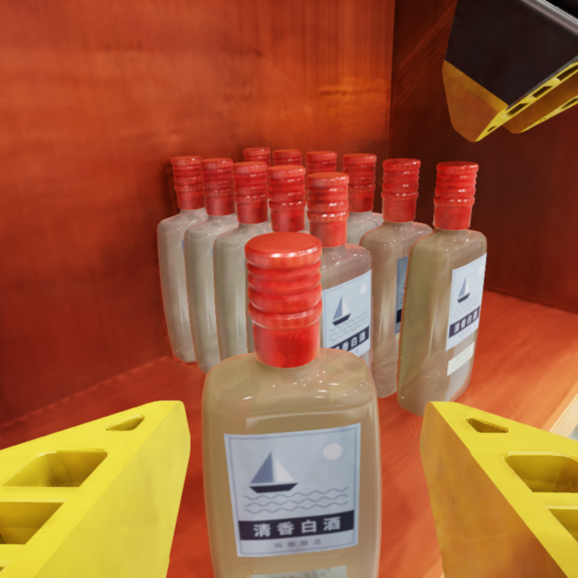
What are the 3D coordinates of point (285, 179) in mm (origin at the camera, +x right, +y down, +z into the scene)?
(-2, -61, 255)

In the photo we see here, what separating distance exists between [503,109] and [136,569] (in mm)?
201

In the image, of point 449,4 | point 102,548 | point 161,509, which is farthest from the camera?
point 449,4

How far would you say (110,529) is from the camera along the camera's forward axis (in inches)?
2.40

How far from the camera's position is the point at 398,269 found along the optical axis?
0.280 m

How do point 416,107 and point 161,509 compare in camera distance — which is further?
point 416,107

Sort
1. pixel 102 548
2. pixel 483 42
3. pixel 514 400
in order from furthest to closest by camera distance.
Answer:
pixel 514 400
pixel 483 42
pixel 102 548

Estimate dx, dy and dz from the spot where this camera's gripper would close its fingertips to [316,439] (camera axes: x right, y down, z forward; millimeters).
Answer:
(5, 19, 46)

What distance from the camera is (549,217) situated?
41.9 centimetres

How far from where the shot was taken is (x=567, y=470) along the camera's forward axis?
0.220ft

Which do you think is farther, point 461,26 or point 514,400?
point 514,400

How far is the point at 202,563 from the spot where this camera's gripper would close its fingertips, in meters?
0.159

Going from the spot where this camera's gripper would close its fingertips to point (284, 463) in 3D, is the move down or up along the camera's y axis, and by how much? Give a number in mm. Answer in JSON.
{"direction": "down", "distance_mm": 27}

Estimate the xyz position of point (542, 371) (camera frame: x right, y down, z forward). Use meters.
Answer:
(0.190, 0.062, 0.342)

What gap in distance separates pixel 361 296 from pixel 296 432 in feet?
0.439

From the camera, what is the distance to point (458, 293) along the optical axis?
0.266 m

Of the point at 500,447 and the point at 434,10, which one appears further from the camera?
the point at 434,10

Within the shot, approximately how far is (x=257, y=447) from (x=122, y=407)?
21.4cm

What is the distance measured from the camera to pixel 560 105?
23.8 cm

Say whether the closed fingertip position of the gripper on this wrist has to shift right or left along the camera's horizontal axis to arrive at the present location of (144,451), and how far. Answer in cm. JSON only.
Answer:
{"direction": "left", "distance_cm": 2.6}

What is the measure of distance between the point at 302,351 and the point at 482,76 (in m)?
0.143

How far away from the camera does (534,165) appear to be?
41.5cm

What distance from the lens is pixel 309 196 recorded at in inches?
9.33

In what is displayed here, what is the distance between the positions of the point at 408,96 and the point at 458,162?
263 millimetres

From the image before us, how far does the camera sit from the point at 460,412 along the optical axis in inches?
3.20

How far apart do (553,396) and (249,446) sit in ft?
0.861

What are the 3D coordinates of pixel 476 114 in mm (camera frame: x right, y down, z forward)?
(84, -78, 203)
